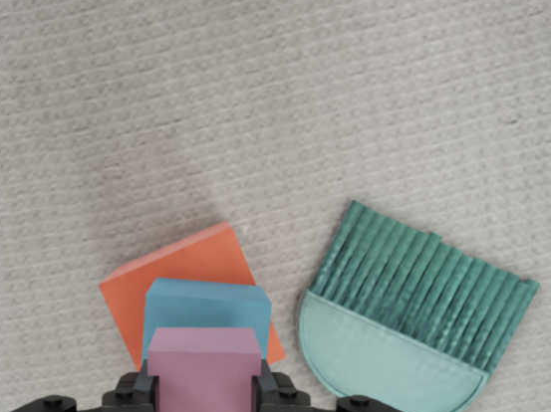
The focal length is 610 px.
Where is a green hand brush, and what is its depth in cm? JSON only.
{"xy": [376, 339], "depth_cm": 36.0}
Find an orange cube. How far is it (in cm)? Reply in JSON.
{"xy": [229, 266], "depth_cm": 29.2}
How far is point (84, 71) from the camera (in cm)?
34.6
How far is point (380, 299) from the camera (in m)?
0.362
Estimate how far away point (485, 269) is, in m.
0.354
